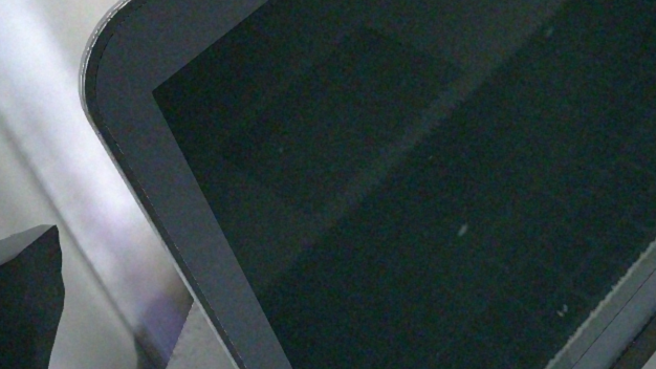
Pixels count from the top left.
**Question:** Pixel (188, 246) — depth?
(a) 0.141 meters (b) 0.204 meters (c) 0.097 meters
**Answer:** a

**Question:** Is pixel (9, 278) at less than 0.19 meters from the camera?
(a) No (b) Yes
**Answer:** b

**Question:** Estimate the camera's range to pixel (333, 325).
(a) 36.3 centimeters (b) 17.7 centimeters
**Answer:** b

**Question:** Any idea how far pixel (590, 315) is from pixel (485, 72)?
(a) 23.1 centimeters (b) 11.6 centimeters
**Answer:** b

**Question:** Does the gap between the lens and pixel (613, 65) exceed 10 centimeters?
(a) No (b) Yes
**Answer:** b

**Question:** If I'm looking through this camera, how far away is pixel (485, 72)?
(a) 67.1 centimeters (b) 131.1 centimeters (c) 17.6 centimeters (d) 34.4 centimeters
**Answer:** c

